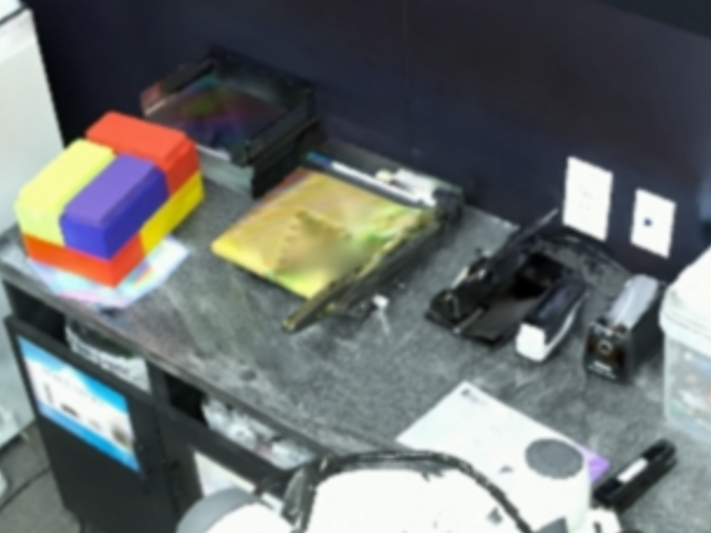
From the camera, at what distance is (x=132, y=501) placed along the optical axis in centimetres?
275.6

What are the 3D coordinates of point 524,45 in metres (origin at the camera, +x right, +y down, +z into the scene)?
(0.275, -0.358, 2.231)

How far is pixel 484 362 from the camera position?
7.298ft

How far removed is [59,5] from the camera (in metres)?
3.013

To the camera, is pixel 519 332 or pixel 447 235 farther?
pixel 447 235

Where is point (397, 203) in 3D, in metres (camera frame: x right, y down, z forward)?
(0.076, -0.113, 2.459)

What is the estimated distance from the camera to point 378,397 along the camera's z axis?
7.147ft

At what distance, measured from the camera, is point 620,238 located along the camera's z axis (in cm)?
233.4

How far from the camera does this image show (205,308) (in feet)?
7.752

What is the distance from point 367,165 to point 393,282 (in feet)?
0.868

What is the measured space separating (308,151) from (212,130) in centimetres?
19.2

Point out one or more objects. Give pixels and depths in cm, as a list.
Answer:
- black cabinet door (104,442): 267.3 cm
- purple toy brick (125,212): 237.4 cm
- black tray (268,144): 254.2 cm

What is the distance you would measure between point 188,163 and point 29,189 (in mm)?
294

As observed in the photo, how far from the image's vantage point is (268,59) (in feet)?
8.742

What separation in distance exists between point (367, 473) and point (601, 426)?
91.0cm

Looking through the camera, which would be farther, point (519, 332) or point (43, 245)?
point (43, 245)

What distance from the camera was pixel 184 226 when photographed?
253.6 cm
